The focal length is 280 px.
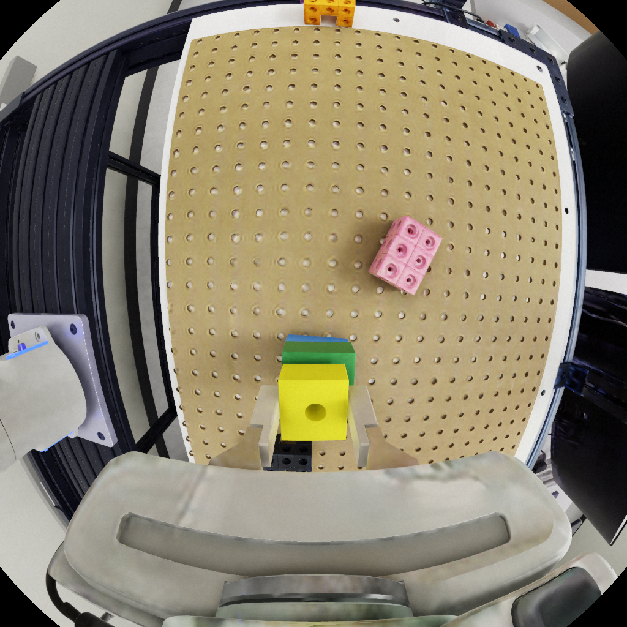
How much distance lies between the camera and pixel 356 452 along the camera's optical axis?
14.7 centimetres

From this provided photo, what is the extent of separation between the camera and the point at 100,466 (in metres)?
0.353

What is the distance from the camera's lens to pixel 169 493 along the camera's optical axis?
85 mm

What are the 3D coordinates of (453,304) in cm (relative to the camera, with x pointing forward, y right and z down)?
(28.0, 15.4, -1.0)

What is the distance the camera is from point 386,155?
0.821 feet

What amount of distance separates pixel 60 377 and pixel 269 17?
554 millimetres

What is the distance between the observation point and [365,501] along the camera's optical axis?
0.288ft

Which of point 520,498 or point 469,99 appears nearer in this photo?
point 520,498

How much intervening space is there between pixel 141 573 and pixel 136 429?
61.52 inches

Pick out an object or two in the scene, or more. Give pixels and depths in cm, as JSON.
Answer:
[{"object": "pink block", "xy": [417, 242], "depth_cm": 22.9}, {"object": "yellow block", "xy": [326, 408], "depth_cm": 18.9}]

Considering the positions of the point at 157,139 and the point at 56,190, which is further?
the point at 157,139

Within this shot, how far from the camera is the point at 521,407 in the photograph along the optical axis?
307mm

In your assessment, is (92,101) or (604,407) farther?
(92,101)

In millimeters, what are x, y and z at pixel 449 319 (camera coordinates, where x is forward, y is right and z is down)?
(283, 150, 7)

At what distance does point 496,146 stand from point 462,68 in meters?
0.119

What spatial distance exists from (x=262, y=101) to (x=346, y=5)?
17.0 cm

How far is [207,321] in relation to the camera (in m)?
0.286

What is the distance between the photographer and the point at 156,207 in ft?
3.443
